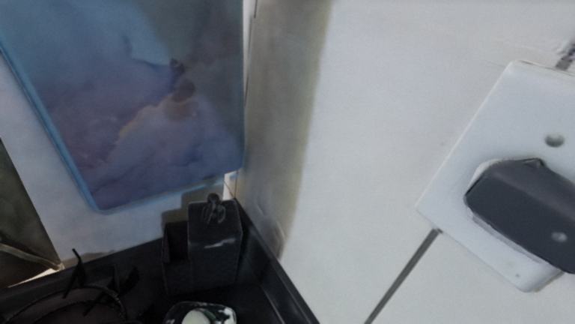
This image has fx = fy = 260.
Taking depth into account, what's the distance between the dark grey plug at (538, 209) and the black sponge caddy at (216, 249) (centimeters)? Approx. 33.4 centimetres
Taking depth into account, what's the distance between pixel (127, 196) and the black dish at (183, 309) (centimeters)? Approx. 17.9 centimetres
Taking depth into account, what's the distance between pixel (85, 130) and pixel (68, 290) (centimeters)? Approx. 19.2 centimetres
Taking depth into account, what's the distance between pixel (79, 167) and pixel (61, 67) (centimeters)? Approx. 11.9 centimetres
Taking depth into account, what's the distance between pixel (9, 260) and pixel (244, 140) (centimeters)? Approx. 34.3 centimetres
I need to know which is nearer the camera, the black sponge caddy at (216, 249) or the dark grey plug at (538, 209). The dark grey plug
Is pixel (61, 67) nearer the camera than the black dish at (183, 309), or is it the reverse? Pixel (61, 67)
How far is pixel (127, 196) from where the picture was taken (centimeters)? Approx. 36.0 centimetres
